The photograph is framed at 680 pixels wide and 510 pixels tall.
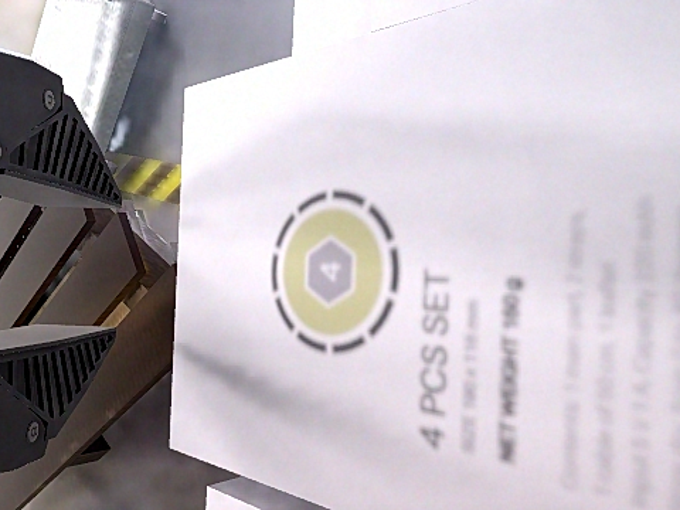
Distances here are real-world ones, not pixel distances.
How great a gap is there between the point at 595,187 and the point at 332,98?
68 mm

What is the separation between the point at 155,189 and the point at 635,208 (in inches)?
70.85

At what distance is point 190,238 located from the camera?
0.616 ft

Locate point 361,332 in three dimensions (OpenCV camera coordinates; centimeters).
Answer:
(0.5, 1.8, 14.4)

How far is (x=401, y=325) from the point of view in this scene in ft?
0.449

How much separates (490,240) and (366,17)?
93mm

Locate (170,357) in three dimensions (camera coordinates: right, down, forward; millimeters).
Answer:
(-287, 174, 1037)

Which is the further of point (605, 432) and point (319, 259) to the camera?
point (319, 259)

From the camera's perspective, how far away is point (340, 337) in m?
0.148

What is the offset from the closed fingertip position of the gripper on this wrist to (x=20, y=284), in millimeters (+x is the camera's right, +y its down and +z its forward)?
(-679, 66, 1246)

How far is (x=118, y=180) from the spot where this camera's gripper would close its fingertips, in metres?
1.859

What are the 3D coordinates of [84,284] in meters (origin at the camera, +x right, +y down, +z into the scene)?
(-0.523, 0.060, 1.243)

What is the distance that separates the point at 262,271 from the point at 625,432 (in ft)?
0.309

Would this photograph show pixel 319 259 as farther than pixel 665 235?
Yes

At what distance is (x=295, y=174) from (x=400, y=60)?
0.129ft

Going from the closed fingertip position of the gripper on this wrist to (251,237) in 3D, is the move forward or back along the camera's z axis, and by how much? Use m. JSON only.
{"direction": "back", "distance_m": 0.028}

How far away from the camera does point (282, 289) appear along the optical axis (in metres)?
0.161

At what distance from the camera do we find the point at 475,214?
12.7 centimetres

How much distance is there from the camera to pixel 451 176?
131 millimetres

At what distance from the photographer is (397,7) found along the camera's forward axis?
14.2 cm

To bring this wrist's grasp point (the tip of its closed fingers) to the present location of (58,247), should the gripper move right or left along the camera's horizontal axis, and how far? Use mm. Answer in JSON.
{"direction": "left", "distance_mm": 530}

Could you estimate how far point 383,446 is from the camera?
0.138m

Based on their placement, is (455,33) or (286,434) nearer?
(455,33)

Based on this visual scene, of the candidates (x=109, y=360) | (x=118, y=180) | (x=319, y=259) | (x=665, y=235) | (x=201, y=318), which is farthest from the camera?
(x=118, y=180)

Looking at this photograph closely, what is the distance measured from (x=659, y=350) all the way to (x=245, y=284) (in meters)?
0.103

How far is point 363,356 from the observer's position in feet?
0.469

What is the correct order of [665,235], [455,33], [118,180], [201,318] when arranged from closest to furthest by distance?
1. [665,235]
2. [455,33]
3. [201,318]
4. [118,180]
